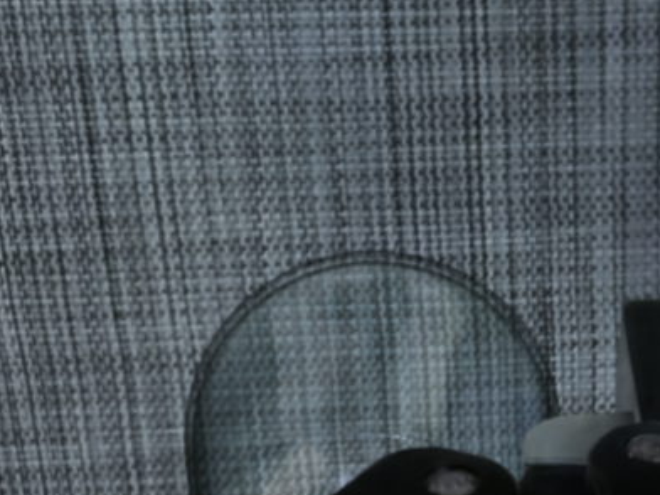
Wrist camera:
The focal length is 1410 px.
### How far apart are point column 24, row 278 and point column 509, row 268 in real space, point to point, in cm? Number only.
12.6

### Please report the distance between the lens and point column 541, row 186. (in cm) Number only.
36.3

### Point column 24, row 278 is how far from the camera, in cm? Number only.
38.2

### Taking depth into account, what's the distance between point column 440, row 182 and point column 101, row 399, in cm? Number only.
11.0

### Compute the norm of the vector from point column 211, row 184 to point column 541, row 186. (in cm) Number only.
8.5

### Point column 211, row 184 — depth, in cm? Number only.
37.0

